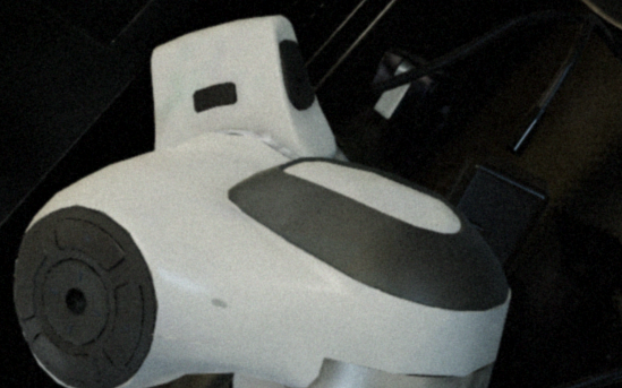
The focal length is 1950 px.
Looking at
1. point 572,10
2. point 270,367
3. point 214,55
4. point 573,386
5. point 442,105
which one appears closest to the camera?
point 270,367

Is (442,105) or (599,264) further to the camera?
(599,264)

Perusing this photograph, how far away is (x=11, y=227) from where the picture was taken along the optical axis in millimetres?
1159

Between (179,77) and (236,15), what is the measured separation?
12.89 inches

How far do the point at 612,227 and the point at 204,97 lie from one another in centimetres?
34.8

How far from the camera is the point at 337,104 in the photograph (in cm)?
118.7

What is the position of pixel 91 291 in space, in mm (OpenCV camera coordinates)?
(-80, 35, 707)

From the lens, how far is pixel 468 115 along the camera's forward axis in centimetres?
115.3

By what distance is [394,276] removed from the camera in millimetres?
701

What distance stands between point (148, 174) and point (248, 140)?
0.267 ft

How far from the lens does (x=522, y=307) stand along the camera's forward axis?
111.2 cm

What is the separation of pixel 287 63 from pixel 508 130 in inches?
13.16

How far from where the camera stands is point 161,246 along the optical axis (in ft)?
2.30

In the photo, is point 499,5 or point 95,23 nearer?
point 95,23

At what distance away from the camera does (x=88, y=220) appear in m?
0.71

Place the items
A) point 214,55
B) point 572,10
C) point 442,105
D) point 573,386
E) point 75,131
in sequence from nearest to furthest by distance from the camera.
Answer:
point 573,386 → point 214,55 → point 442,105 → point 75,131 → point 572,10

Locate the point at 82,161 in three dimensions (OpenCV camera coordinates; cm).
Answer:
(-13.6, -2.0, 116.2)

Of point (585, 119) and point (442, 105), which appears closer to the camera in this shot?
point (442, 105)

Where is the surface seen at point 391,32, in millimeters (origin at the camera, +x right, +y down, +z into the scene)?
(49, -99, 1185)

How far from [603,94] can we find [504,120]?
60mm

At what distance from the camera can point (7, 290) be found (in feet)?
3.92

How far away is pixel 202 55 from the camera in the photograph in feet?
2.77

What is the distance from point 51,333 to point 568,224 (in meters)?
0.46
